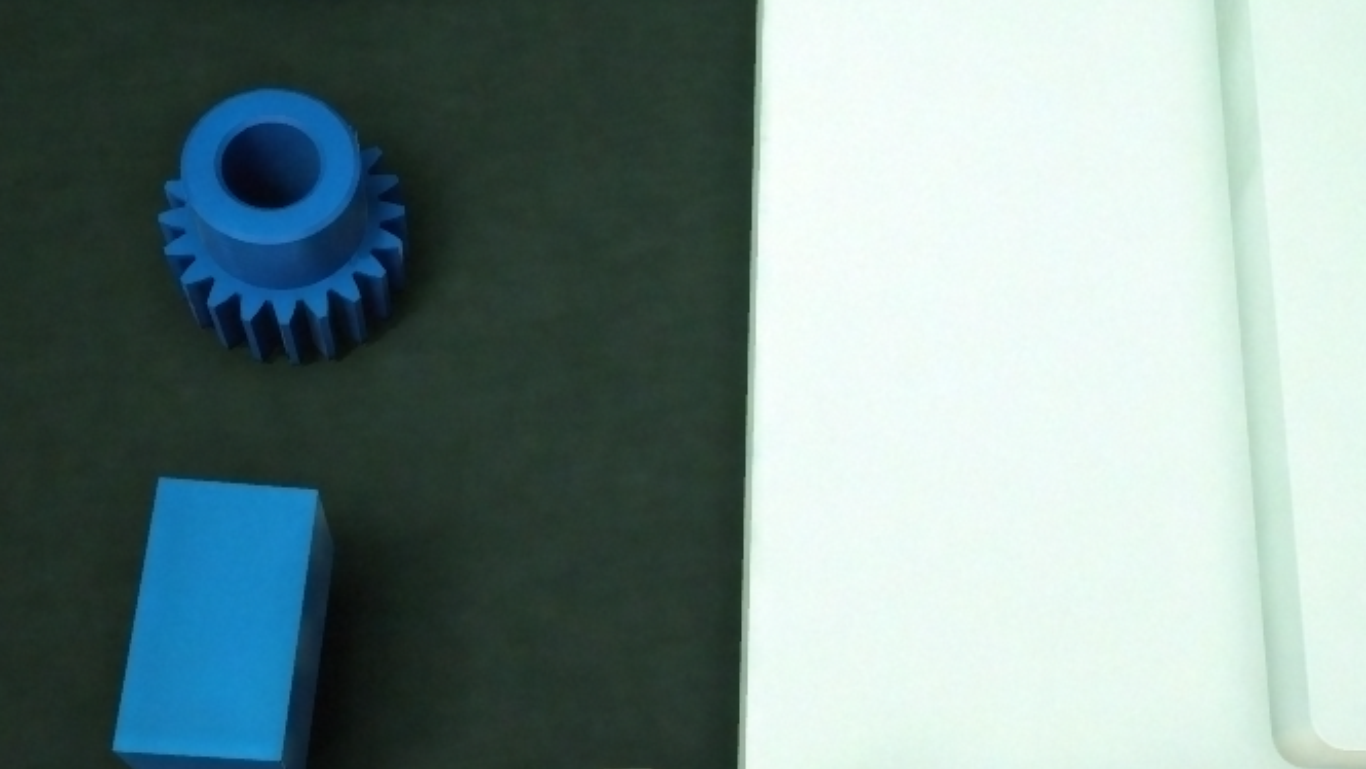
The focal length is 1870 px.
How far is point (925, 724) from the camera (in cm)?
16.8
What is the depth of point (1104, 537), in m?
0.177
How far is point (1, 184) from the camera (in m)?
0.180
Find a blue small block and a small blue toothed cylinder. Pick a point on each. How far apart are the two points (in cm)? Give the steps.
Blue small block: at (206, 663), depth ≈ 14.0 cm
Small blue toothed cylinder: at (296, 243), depth ≈ 16.1 cm
Gap across the image ≈ 3.3 cm
Depth gap = 16.1 - 14.0 = 2.1 cm
Straight-line distance = sqrt(gap across the image^2 + depth gap^2) = sqrt(3.3^2 + 2.1^2) = 3.9 cm
